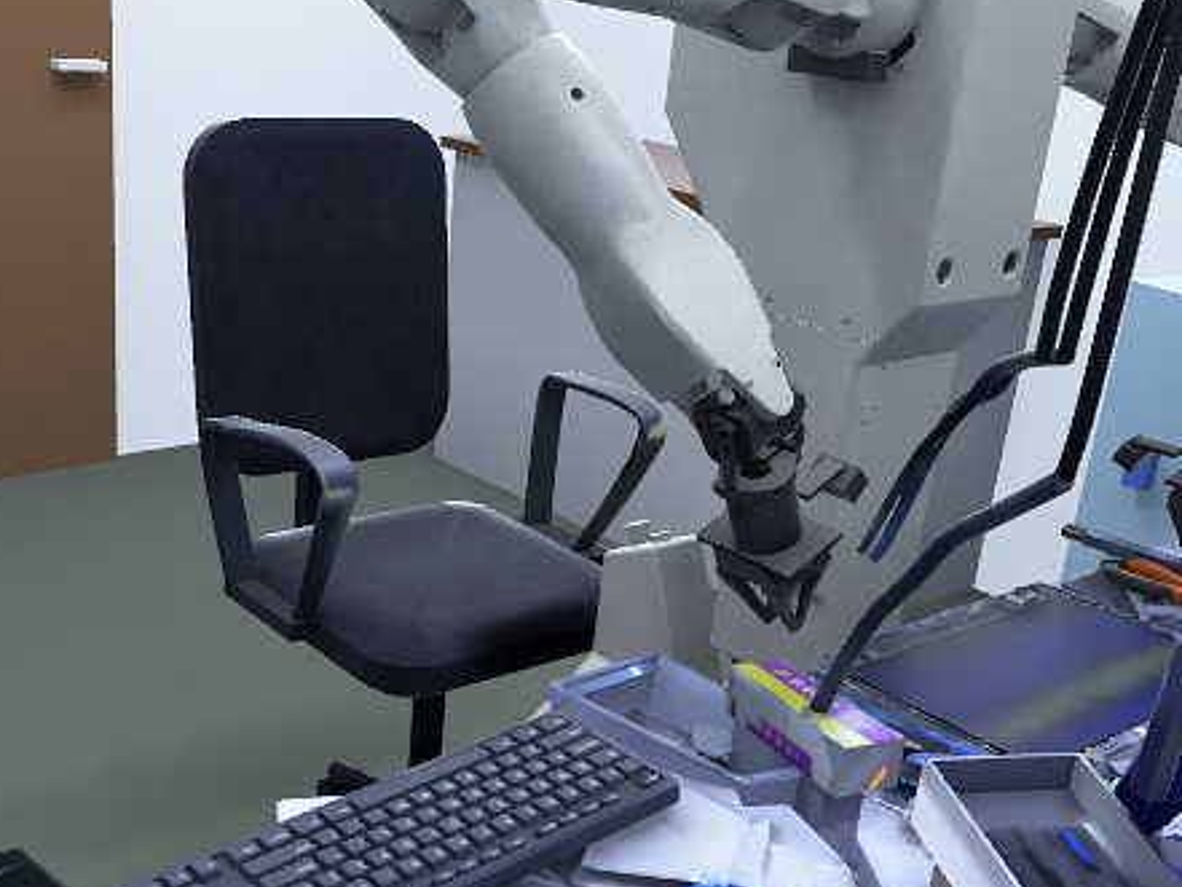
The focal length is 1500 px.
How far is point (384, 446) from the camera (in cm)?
238.1
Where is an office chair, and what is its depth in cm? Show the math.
Location: (357, 296)
Opposite edges: (182, 191), (574, 656)
Apparent size = √((574 − 182)² + (656 − 191)²) = 608 px
Actual size ≈ 84.9 cm
Depth = focal length × actual size / apparent size = 1500 × 84.9 / 608 = 209.5 cm
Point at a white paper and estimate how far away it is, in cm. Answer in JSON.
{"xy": [682, 832], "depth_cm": 102.6}
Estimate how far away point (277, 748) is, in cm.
269.7
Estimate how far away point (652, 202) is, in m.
1.12
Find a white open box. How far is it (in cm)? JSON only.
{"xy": [1100, 880], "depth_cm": 93.6}
